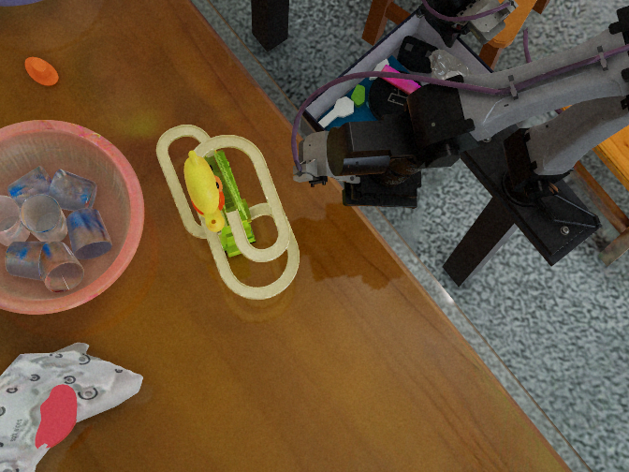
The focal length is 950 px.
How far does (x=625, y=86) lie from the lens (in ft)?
3.207

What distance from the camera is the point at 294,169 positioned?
116.0cm

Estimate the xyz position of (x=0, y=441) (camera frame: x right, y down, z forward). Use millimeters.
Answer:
(-392, 257, 1201)

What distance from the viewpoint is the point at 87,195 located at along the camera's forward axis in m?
1.297

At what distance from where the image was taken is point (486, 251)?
160.8 centimetres

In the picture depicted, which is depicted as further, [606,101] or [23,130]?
[23,130]

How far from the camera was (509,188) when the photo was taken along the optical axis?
134.5cm

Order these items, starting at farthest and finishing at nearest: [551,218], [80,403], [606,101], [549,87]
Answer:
[551,218] > [80,403] > [606,101] > [549,87]

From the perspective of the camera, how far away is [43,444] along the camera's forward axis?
1.192 metres

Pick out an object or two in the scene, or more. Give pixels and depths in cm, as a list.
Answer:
- translucent cup (59, 265): 131.1 cm
- toy slide track (227, 232): 127.1 cm
- white plastic wrapper (18, 429): 120.5 cm

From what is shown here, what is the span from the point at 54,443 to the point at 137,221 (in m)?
0.296

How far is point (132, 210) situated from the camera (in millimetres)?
1243

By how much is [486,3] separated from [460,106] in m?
0.467

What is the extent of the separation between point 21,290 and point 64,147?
19.9 cm

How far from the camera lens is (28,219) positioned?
1289mm

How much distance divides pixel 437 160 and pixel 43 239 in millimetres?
560

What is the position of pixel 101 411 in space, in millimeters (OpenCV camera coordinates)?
(-280, 231, 1258)

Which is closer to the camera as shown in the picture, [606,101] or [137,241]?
[606,101]
